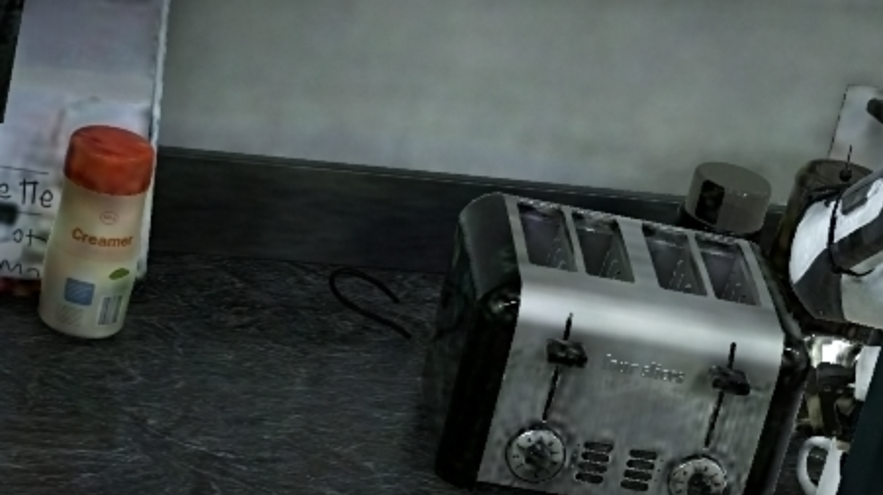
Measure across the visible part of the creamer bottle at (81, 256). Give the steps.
Real span ≈ 7.9 cm
Endpoints: (45, 249), (136, 268)
Span in the image = sqrt((136 - 45)^2 + (268 - 249)^2) = 93 px
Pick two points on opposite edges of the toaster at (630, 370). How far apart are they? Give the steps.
Real span ≈ 33.4 cm
Endpoints: (430, 332), (800, 403)
Span in the image = sqrt((800 - 430)^2 + (403 - 332)^2) = 377 px
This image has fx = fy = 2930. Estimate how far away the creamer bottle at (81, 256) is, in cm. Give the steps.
Depth = focal length * real span / span in the image = 2930 * 7.9 / 93 = 248.9 cm
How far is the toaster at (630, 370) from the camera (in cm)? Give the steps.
Depth = focal length * real span / span in the image = 2930 * 33.4 / 377 = 259.6 cm
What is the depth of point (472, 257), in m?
2.471
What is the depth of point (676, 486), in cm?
245.6
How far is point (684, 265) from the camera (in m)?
2.574
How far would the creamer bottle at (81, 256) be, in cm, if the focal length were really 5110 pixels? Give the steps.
Depth = focal length * real span / span in the image = 5110 * 7.9 / 93 = 434.1 cm
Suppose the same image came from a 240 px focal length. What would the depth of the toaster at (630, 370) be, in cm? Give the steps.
Depth = focal length * real span / span in the image = 240 * 33.4 / 377 = 21.3 cm
